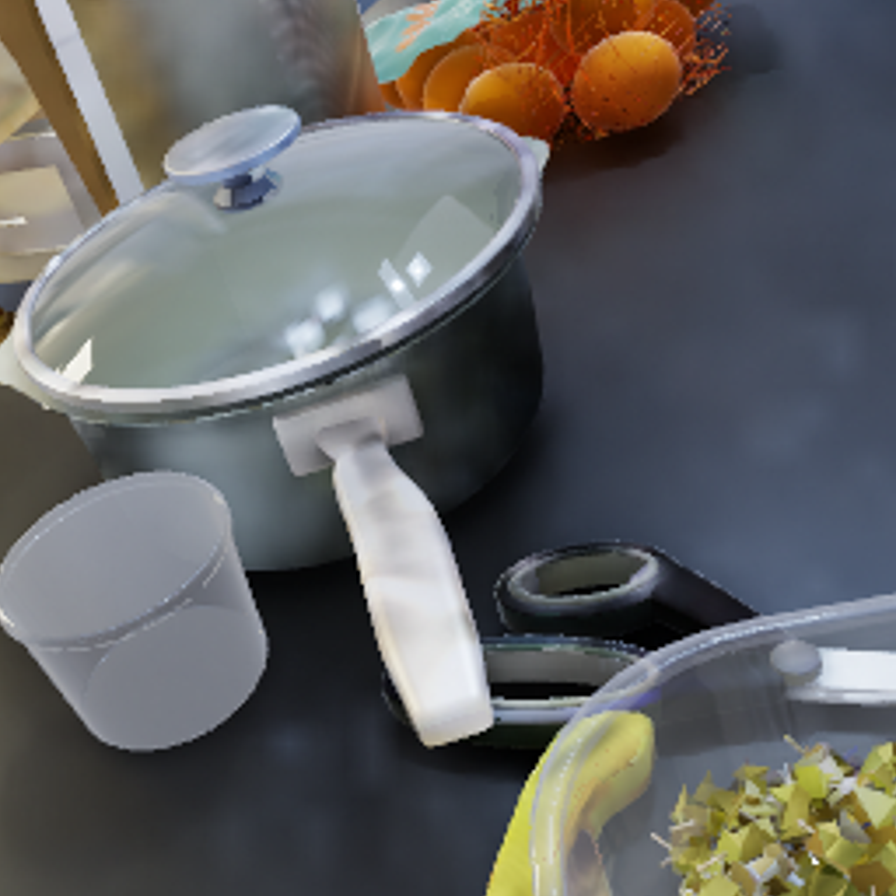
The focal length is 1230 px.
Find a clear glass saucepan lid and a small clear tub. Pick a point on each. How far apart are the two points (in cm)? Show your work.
Clear glass saucepan lid: at (400, 229), depth ≈ 40.6 cm
Small clear tub: at (159, 579), depth ≈ 36.9 cm
Gap across the image ≈ 13.7 cm
Depth gap = 40.6 - 36.9 = 3.7 cm
Total distance = sqrt(gap across the image^2 + depth gap^2) = sqrt(13.7^2 + 3.7^2) = 14.2 cm
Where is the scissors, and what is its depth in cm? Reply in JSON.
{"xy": [561, 635], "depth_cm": 37.5}
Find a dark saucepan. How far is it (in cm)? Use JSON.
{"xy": [358, 456], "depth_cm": 36.1}
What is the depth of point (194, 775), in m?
0.386
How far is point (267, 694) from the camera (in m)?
0.403
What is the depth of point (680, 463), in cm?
42.7
